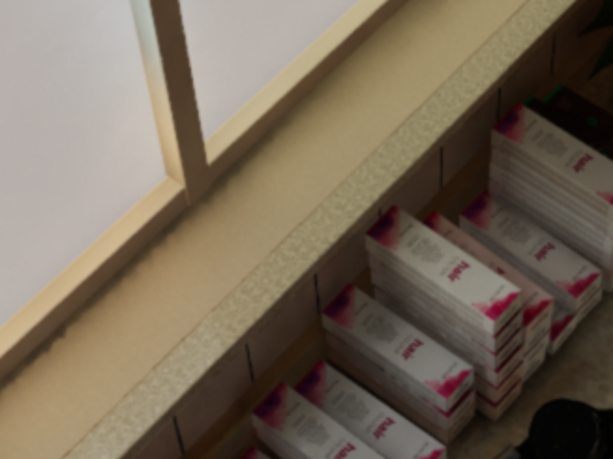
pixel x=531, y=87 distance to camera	1.9 m
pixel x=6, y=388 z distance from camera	1.6 m
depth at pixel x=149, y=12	1.4 m
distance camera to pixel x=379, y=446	1.7 m
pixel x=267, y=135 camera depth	1.7 m
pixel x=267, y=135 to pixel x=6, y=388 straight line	0.4 m
